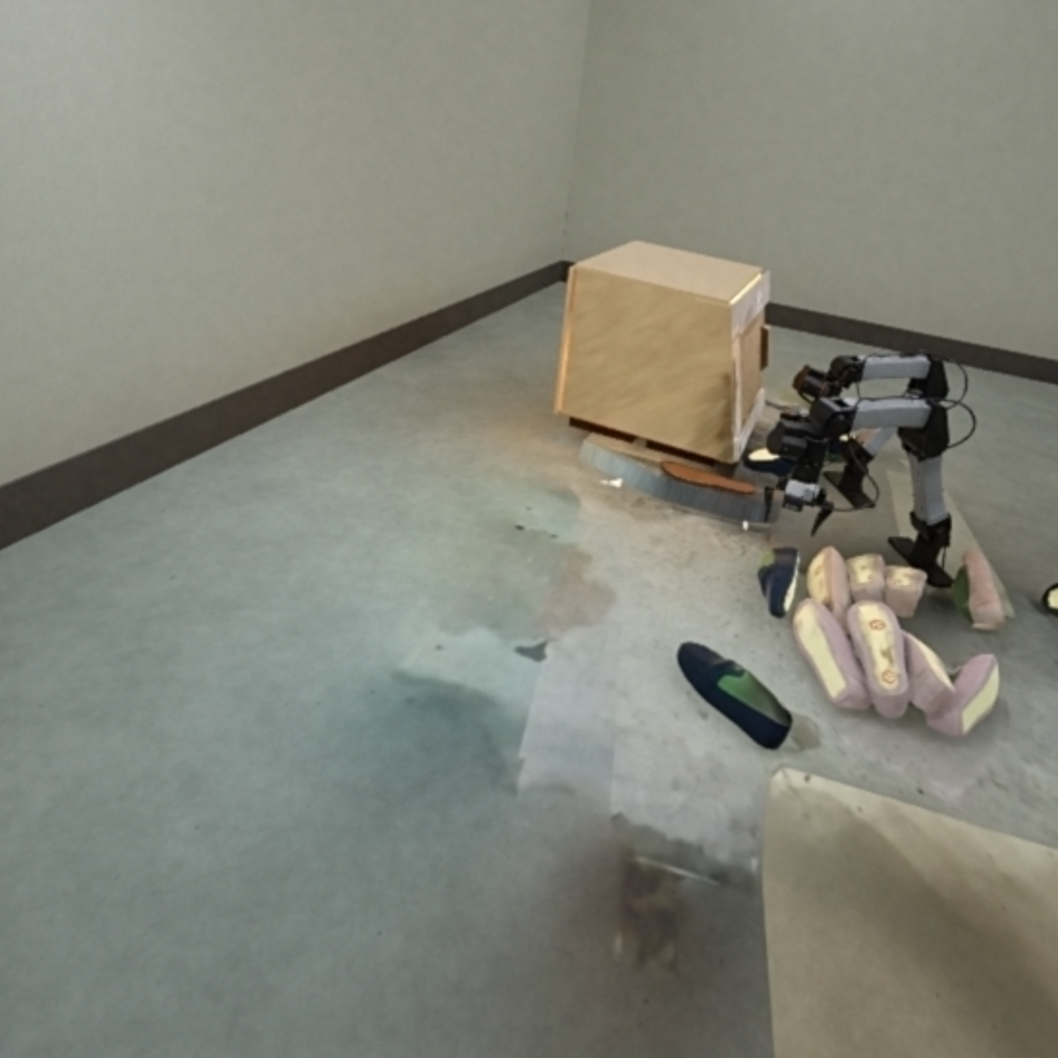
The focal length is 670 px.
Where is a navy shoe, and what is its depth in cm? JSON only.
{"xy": [769, 721], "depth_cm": 105.7}
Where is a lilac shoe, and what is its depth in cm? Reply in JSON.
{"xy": [823, 657], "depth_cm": 122.0}
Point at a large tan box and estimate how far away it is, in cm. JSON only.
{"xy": [697, 365], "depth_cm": 167.3}
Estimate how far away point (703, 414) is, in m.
1.723
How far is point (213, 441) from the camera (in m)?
1.667
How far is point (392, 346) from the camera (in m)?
2.349
